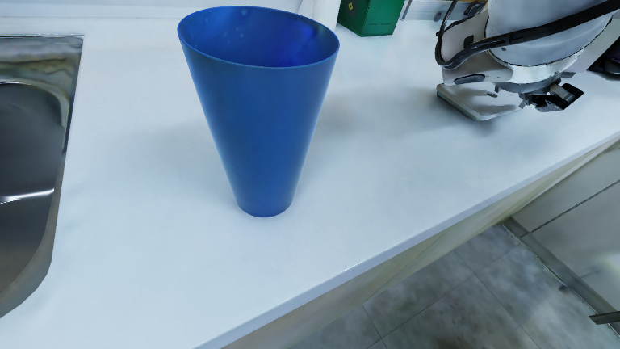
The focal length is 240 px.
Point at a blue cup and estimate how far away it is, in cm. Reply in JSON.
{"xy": [282, 96], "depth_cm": 11.9}
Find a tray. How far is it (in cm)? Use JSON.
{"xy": [466, 111], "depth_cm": 40.0}
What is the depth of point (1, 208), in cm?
39.6
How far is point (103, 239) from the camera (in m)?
0.190
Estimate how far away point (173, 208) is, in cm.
21.7
